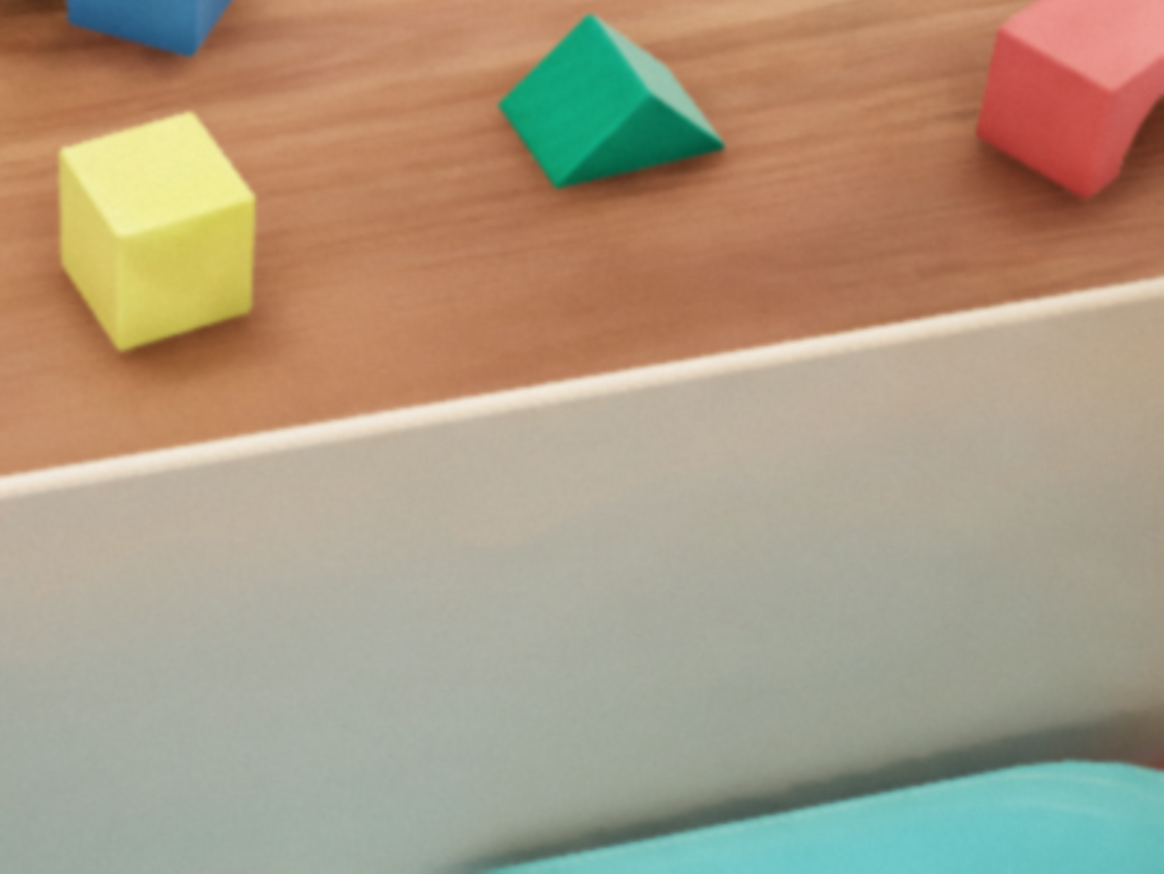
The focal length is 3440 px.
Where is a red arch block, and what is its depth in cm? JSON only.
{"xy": [1059, 80], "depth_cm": 70.1}
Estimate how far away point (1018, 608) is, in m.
0.517
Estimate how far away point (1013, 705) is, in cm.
54.7
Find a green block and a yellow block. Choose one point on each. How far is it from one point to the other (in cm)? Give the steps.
Green block: at (564, 107), depth: about 71.0 cm
Yellow block: at (186, 268), depth: about 65.4 cm
Gap across the image: about 8.2 cm
Depth gap = 71.0 - 65.4 = 5.6 cm
Straight-line distance = sqrt(gap across the image^2 + depth gap^2) = sqrt(8.2^2 + 5.6^2) = 9.9 cm
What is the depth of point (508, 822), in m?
0.528
